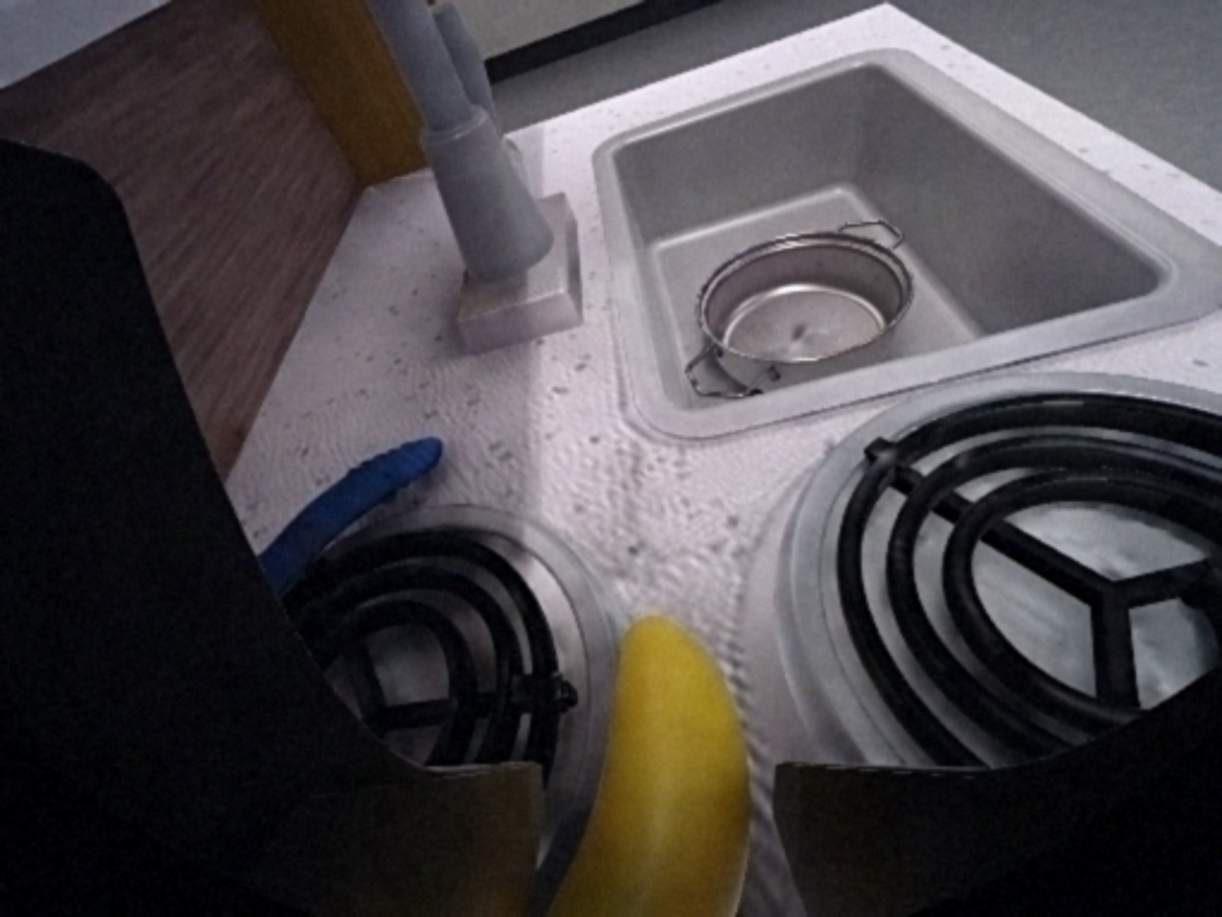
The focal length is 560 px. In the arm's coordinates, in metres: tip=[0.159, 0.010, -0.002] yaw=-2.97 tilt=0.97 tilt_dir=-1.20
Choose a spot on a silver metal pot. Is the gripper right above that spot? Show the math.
Silver metal pot: pixel (774, 330)
Going straight down, the gripper lands at: (673, 798)
Offset right in the picture ≈ 0.058 m
Offset up in the picture ≈ 0.223 m
Picture right, in the arm's axes = (cos(yaw), sin(yaw)) = (cos(-2.97), sin(-2.97)) = (-0.985, -0.171)
Picture up, in the arm's axes = (-sin(yaw), cos(yaw)) = (0.171, -0.985)
Move = offset right × picture right + offset up × picture up = 0.058 × (-0.985, -0.171) + 0.223 × (0.171, -0.985) = (-0.019, -0.230) m
Target = tip + move = (0.159, 0.010) + (-0.019, -0.230) = (0.140, -0.220) m
Distance to move = √((-0.019)² + (-0.230)²) = 0.231 m
Lined up (within 0.02 m)? 0.231 ≥ 0.02, so no
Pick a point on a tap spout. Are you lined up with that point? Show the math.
Tap spout: pixel (428, 72)
Going straight down, the gripper lands at: (673, 798)
Offset right in the picture ≈ -0.055 m
Offset up in the picture ≈ 0.209 m
Picture right, in the arm's axes = (cos(yaw), sin(yaw)) = (cos(-2.97), sin(-2.97)) = (-0.985, -0.171)
Picture up, in the arm's axes = (-sin(yaw), cos(yaw)) = (0.171, -0.985)
Move = offset right × picture right + offset up × picture up = -0.055 × (-0.985, -0.171) + 0.209 × (0.171, -0.985) = (0.090, -0.196) m
Target = tip + move = (0.159, 0.010) + (0.090, -0.196) = (0.249, -0.186) m
Distance to move = √(0.090² + (-0.196)²) = 0.216 m
Lined up (within 0.02 m)? 0.216 ≥ 0.02, so no
